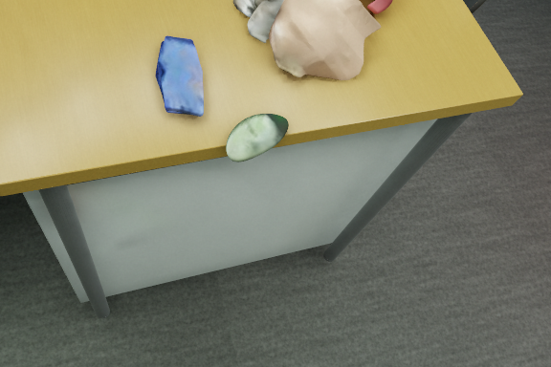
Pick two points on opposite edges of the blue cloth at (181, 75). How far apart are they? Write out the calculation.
Actual span ≈ 7.6 cm
Endpoints: (155, 75), (202, 75)
Span in the image = 202 − 155 = 47 px
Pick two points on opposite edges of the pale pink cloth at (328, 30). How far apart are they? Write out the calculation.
Actual span ≈ 16.0 cm
Endpoints: (279, 8), (363, 47)
Span in the image = √((363 − 279)² + (47 − 8)²) = 93 px
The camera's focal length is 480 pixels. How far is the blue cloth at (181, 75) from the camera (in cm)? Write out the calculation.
Depth = focal length × actual span ÷ span in the image = 480 × 7.6 ÷ 47 = 77.6 cm
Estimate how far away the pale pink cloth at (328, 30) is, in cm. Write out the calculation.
Depth = focal length × actual span ÷ span in the image = 480 × 16.0 ÷ 93 = 82.6 cm
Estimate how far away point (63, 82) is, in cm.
74.2
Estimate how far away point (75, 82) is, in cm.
74.5
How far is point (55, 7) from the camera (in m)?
0.802
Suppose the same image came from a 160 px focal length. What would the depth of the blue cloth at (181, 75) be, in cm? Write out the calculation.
Depth = focal length × actual span ÷ span in the image = 160 × 7.6 ÷ 47 = 25.9 cm
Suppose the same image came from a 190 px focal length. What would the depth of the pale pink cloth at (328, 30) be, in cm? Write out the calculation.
Depth = focal length × actual span ÷ span in the image = 190 × 16.0 ÷ 93 = 32.7 cm
